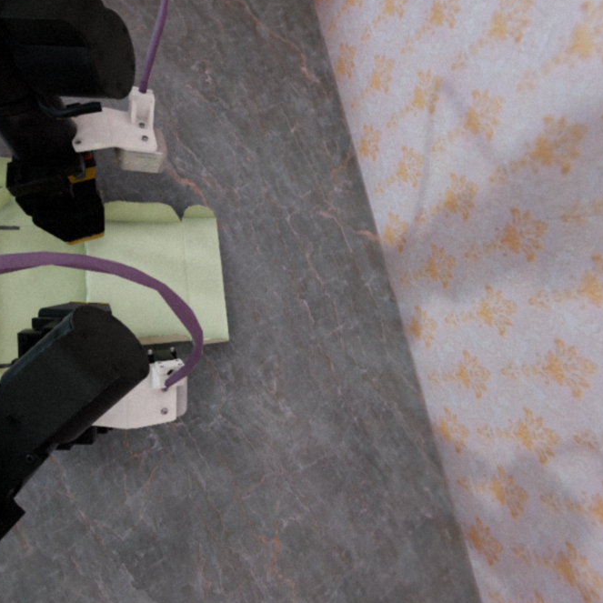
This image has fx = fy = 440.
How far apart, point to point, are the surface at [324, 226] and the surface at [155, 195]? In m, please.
0.235 m.
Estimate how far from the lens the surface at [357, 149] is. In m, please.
0.675 m.
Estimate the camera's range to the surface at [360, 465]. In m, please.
0.575 m.
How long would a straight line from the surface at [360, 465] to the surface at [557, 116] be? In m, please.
0.452 m.
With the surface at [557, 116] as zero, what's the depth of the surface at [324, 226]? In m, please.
0.216 m.
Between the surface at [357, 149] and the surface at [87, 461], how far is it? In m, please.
0.554 m.
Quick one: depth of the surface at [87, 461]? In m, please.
0.446 m.
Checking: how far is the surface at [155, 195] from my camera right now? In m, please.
0.528 m.
